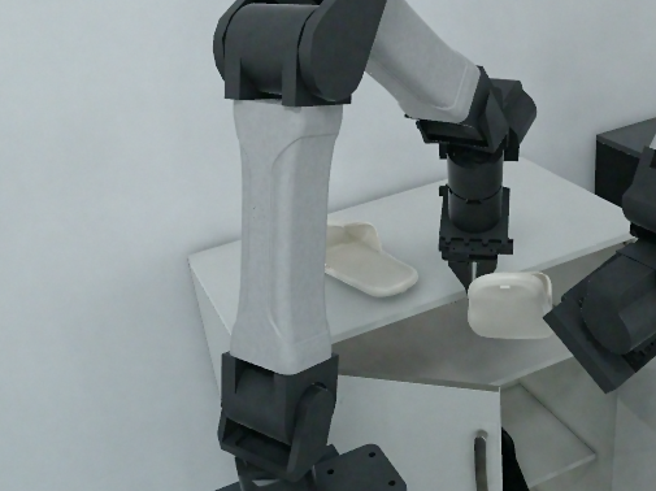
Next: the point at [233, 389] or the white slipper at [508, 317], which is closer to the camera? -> The point at [233, 389]
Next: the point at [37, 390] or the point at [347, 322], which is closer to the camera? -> The point at [347, 322]
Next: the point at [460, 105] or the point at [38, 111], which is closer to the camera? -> The point at [460, 105]
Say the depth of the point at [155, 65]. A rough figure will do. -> 110 cm
